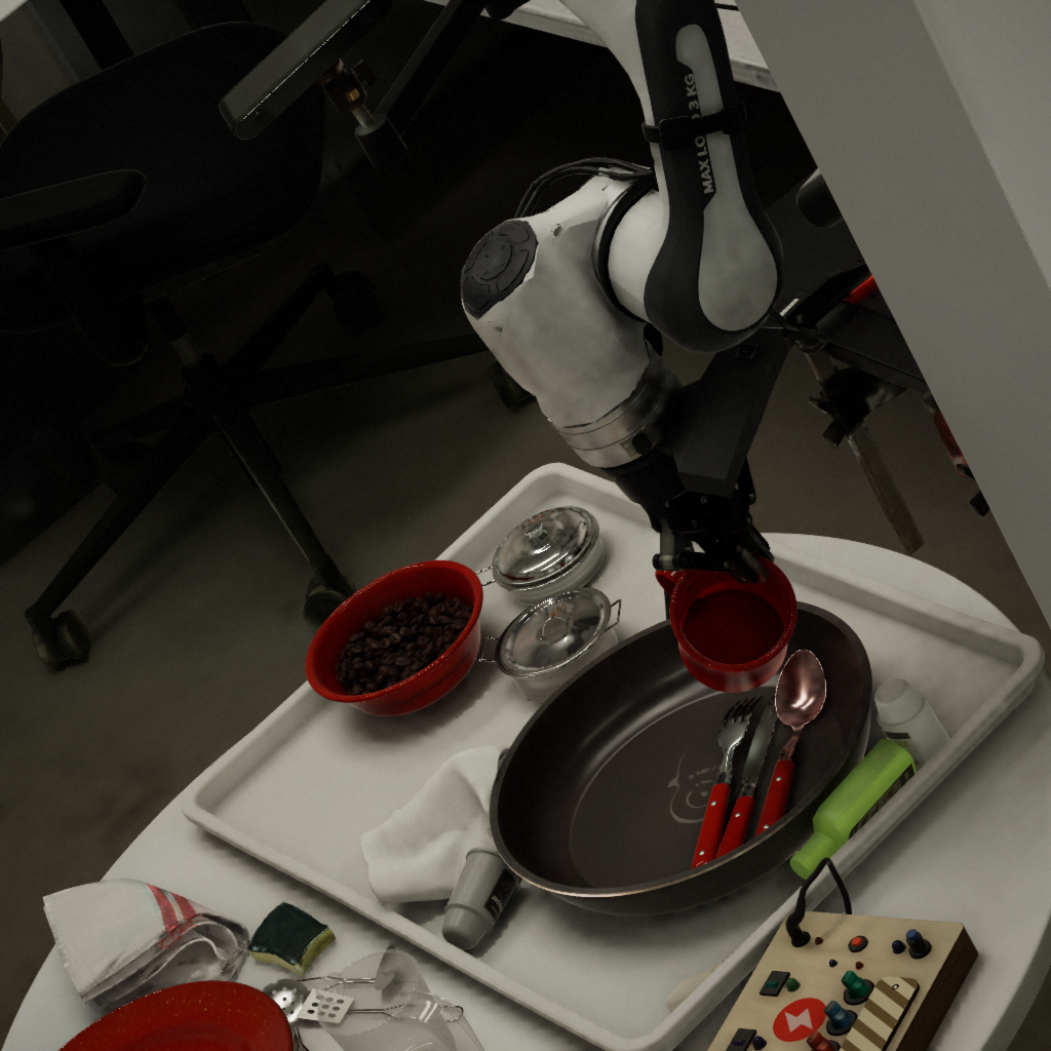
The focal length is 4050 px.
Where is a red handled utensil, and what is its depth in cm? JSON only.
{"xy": [808, 699], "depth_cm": 307.7}
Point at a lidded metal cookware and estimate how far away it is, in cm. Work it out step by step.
Position in the image: (545, 542)
Opposite edges: (494, 574), (592, 516)
Apparent span = sqrt((592 - 494)**2 + (574 - 516)**2) = 114 px
Real span ~ 9.5 cm
Depth = focal length * real span / apparent span = 4050 * 9.5 / 114 = 337.5 cm
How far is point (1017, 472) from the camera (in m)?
1.38
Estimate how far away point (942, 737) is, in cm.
295.2
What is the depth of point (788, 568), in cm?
320.4
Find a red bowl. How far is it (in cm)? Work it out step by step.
Position in the image: (385, 702)
Opposite edges: (321, 696), (482, 589)
Apparent span = sqrt((482 - 321)**2 + (696 - 589)**2) = 193 px
Real span ~ 15.8 cm
Depth = focal length * real span / apparent span = 4050 * 15.8 / 193 = 331.6 cm
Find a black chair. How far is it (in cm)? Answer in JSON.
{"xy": [156, 203], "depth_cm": 471.6}
